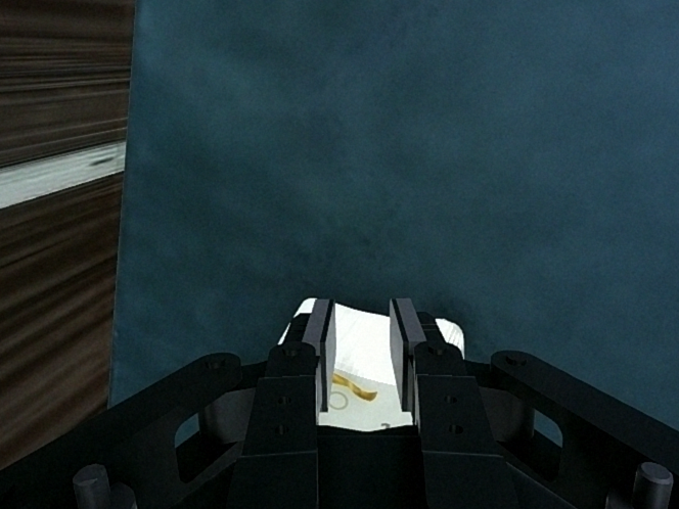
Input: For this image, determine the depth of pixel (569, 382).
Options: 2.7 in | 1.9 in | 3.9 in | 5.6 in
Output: 3.9 in
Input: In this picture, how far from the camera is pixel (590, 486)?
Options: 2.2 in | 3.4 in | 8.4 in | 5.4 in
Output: 3.4 in
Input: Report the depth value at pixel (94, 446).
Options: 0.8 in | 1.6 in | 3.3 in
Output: 3.3 in
